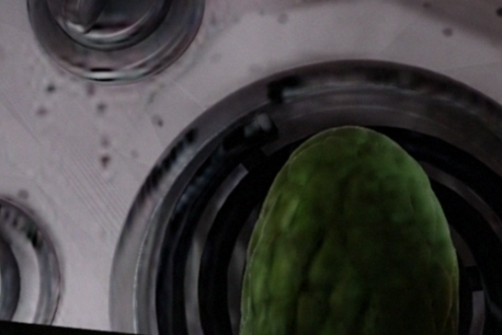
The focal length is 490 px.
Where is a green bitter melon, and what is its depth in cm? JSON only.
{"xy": [369, 272], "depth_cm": 7.7}
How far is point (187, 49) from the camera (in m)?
0.146
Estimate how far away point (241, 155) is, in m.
0.124
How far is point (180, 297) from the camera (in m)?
0.120
